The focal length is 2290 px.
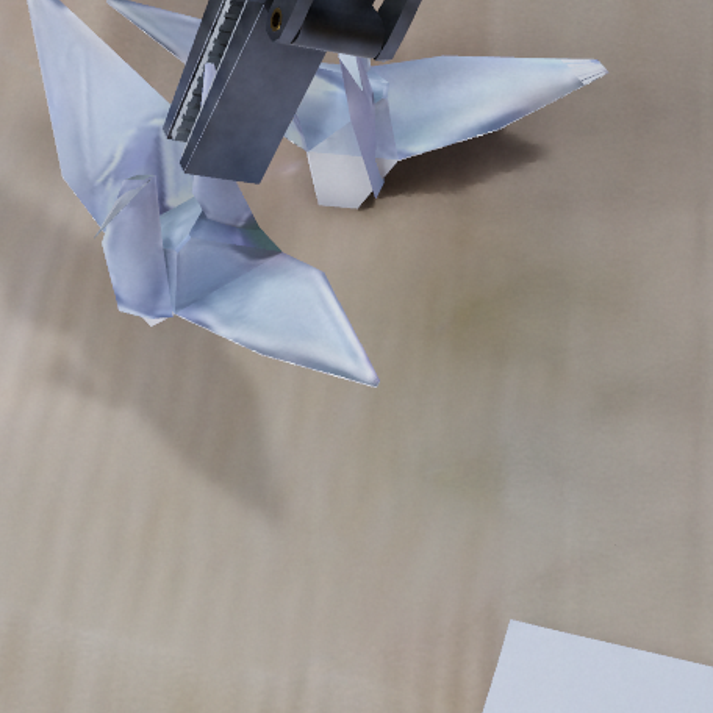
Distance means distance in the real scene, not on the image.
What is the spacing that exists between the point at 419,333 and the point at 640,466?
0.083 metres

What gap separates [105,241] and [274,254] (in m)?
0.056

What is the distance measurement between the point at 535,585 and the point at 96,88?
0.651ft

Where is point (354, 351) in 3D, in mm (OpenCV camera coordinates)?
(-1, -1, 610)

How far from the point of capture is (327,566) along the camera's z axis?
0.695 metres

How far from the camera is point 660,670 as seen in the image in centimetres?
67.7

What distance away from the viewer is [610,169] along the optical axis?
2.557 ft

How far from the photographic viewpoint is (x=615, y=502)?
70.9 centimetres

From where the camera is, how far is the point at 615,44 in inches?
31.89

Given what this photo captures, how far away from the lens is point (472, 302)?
74.8 cm

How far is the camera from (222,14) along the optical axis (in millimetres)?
607

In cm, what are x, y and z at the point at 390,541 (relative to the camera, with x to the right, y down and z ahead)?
(1.0, 5.6, 70.0)

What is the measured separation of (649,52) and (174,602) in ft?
0.883

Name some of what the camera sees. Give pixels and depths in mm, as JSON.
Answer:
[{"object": "origami crane", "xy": [254, 286], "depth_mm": 651}]

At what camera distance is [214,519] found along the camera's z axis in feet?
2.305
